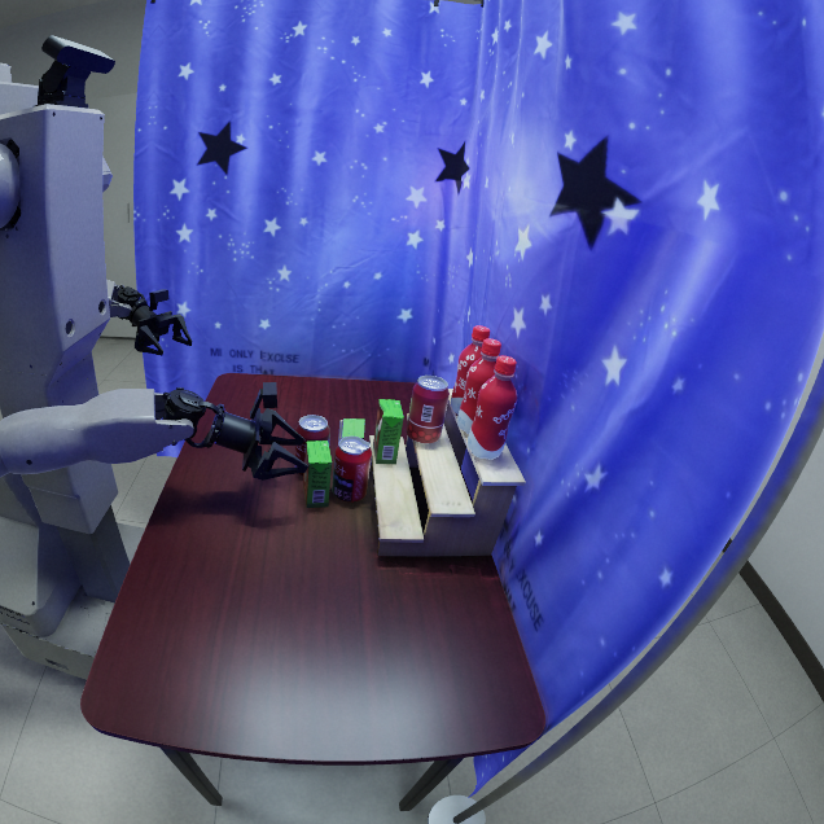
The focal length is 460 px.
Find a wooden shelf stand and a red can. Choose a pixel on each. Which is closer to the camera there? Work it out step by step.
Wooden shelf stand: at (472, 530), depth ≈ 70.3 cm
Red can: at (347, 455), depth ≈ 78.7 cm
Depths: 70.3 < 78.7
Answer: wooden shelf stand
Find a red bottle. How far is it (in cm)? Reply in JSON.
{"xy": [502, 398], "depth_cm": 63.2}
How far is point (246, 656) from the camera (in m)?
0.53
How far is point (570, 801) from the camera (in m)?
0.78
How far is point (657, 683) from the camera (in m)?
1.10
